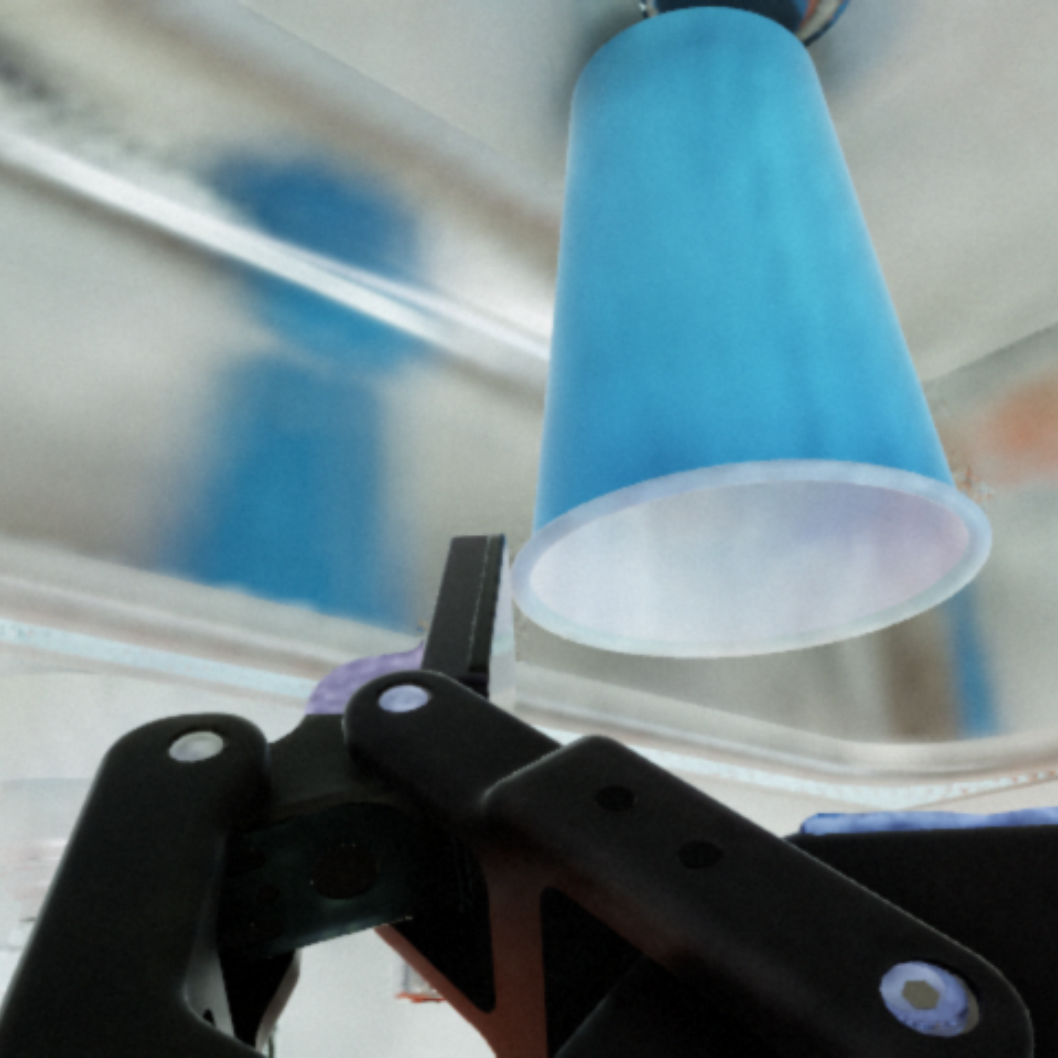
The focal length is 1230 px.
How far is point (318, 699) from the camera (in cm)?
12.7
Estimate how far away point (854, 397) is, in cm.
20.6
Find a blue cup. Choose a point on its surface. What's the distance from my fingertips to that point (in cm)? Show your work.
Where the fingertips would meet: pixel (812, 543), depth ≈ 17.2 cm
Blue cup: pixel (768, 375), depth ≈ 20.4 cm
Forward = object depth - fingertip depth = 20.4 - 17.2 = 3.2 cm
Right of the fingertips ≈ -0.1 cm
Down from the fingertips ≈ -2.7 cm
Straight-line distance = sqrt(forward^2 + right^2 + down^2) = sqrt(3.2^2 + (-0.1)^2 + (-2.7)^2) = 4.2 cm
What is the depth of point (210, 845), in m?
0.096
